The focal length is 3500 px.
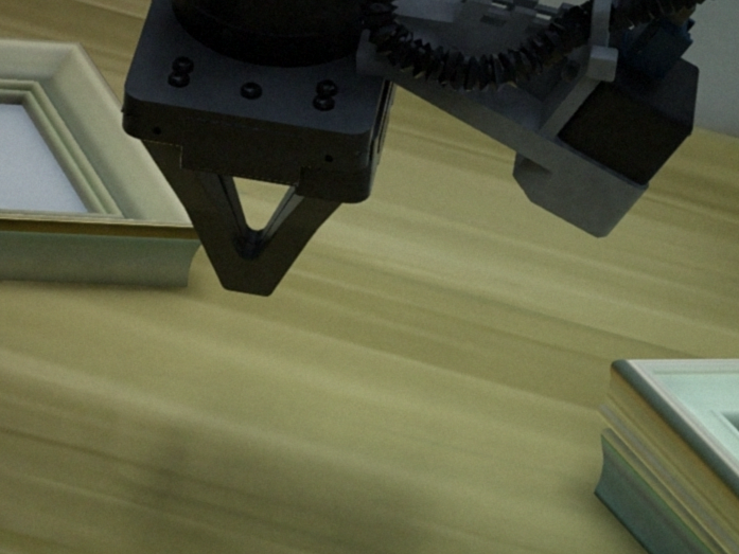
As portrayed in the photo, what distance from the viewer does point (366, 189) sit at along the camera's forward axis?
91.0cm

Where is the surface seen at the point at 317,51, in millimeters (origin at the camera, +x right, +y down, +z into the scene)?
(-14, -59, 910)

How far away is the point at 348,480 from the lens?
100.3 centimetres

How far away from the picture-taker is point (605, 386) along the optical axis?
1.098 metres

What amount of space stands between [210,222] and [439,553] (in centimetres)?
11.2

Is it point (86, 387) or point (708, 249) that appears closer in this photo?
point (86, 387)

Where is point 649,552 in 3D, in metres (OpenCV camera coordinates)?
(0.080, 0.079, 1.002)

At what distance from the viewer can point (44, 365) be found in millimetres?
1026

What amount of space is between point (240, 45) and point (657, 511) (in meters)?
0.194

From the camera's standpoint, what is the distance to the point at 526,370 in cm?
109.6

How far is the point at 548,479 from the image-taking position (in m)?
1.032

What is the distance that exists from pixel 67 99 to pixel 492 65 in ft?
1.006

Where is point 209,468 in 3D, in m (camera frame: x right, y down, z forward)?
(-0.045, 0.054, 0.991)

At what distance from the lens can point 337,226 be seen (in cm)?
116.5

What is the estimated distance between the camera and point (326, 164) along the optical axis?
900 millimetres

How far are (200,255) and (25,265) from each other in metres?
0.070

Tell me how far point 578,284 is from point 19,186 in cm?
19.0

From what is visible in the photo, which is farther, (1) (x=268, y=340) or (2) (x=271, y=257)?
(1) (x=268, y=340)

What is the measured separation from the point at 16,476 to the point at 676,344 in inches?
10.49

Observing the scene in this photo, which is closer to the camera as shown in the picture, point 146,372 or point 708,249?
point 146,372

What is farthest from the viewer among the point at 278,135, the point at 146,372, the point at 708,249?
the point at 708,249

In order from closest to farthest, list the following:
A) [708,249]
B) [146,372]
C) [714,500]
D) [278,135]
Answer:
[278,135] → [714,500] → [146,372] → [708,249]

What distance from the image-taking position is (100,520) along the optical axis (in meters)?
0.951
